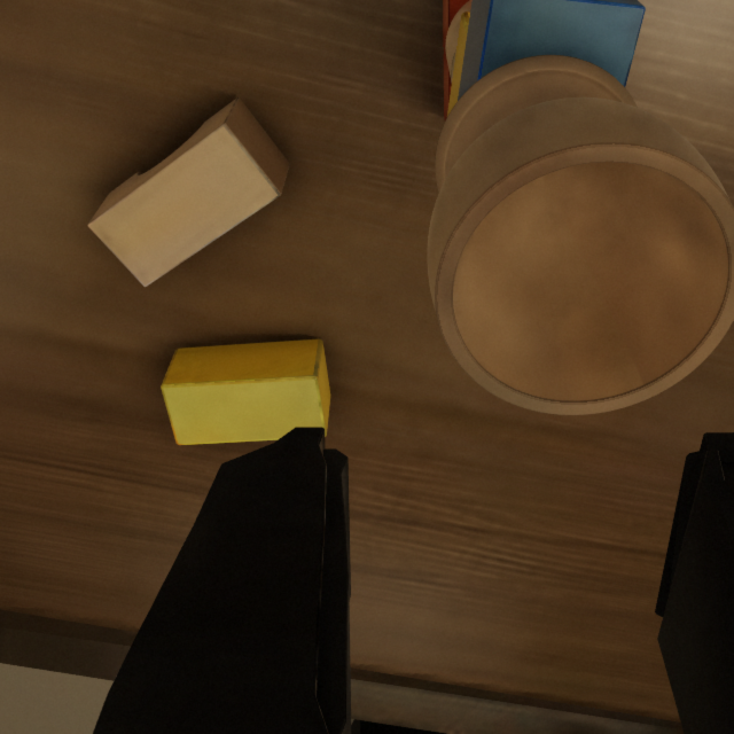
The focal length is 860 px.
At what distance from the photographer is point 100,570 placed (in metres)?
0.427

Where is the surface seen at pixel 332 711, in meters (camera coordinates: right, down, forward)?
(-0.002, 0.025, 0.062)

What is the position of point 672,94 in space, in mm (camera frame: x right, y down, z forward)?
(103, -91, 290)

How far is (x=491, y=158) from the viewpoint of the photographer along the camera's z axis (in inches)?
5.14

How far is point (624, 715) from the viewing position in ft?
1.578

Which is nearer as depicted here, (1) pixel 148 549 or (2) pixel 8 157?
(2) pixel 8 157

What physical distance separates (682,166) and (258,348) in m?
0.241

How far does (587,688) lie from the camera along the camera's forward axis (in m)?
0.468

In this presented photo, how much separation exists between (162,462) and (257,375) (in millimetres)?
87

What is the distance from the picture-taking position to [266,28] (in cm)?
28.2

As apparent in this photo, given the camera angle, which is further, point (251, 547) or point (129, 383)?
point (129, 383)

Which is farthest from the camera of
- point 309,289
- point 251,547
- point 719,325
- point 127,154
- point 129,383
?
point 129,383

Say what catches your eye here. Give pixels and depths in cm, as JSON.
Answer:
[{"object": "cup", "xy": [552, 185], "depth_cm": 15.9}, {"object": "natural wood arch block", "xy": [242, 162], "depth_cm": 27.8}, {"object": "long yellow block", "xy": [240, 391], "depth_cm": 32.9}]

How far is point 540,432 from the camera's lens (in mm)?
372

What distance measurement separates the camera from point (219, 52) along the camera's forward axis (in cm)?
28.7

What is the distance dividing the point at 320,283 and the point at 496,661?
9.46 inches

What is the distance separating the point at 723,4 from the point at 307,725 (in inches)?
11.07

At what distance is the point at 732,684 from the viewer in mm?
75
